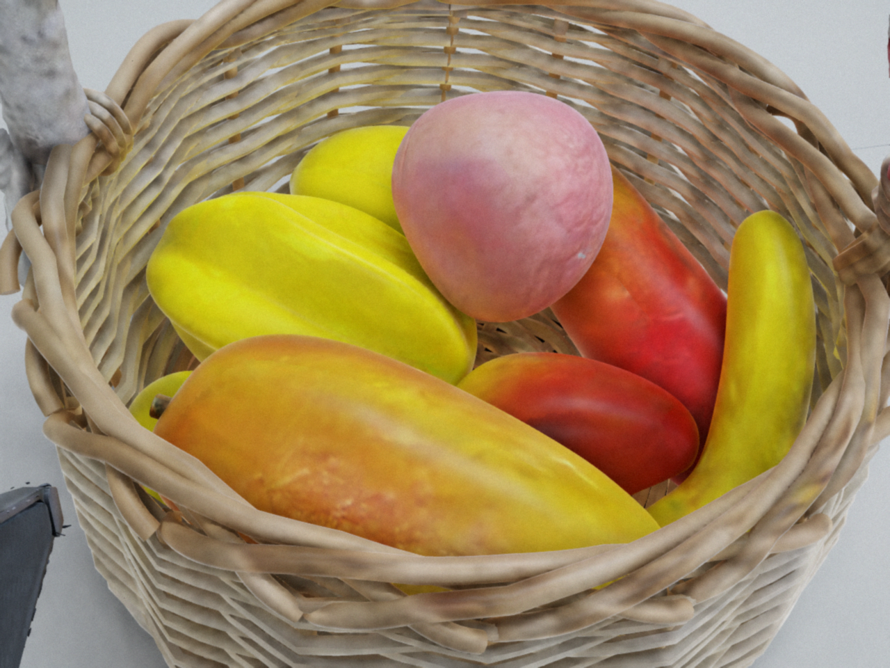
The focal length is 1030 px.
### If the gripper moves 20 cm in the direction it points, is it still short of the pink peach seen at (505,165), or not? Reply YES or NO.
NO

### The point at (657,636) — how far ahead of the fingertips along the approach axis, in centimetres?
Looks like 6.1 cm.

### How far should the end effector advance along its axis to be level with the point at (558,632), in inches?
1.9 in along the approach axis.

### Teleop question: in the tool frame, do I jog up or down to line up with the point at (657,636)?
To aim directly at the point at (657,636), the end effector must shift, in its own frame, down.

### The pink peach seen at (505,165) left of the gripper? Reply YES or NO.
NO

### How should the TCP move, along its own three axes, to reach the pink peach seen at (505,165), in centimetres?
It's 1.3 cm right, 1.8 cm down and 15.3 cm forward in the gripper's frame.

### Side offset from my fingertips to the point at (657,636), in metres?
Roughly 0.038 m right for the point at (657,636).

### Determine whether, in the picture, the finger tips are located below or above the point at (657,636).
In the picture, the finger tips are above the point at (657,636).

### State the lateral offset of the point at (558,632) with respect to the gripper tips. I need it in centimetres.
1.8 cm right, approximately.

